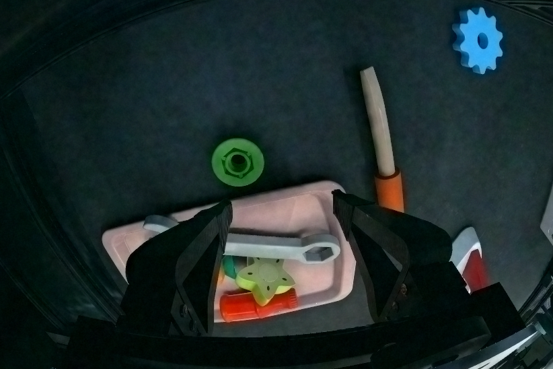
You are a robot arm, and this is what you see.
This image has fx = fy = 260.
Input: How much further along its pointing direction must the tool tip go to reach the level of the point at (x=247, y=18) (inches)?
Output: Roughly 1.8 inches ahead of the tips.
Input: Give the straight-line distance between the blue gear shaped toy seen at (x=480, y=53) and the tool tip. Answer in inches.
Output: 7.3 inches, roughly.
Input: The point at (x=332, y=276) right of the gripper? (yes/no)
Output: yes
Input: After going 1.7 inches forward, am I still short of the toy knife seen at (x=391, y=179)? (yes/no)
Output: no
